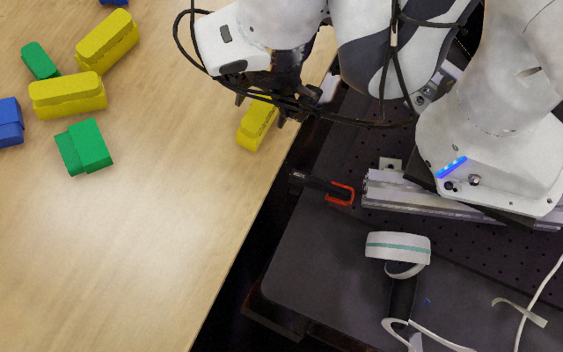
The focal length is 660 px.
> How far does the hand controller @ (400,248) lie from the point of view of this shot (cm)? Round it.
Estimated at 88 cm.
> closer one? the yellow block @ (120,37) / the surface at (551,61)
The surface at (551,61) is closer.
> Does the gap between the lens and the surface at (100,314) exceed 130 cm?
No.
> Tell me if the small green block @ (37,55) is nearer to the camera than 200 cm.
Yes.
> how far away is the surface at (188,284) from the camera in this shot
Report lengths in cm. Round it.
Maybe 87 cm.
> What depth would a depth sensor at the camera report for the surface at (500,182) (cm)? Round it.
Approximately 89 cm.
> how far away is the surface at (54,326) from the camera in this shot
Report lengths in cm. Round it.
84 cm from the camera.
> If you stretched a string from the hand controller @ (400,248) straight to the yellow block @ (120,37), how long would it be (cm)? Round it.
I get 49 cm.
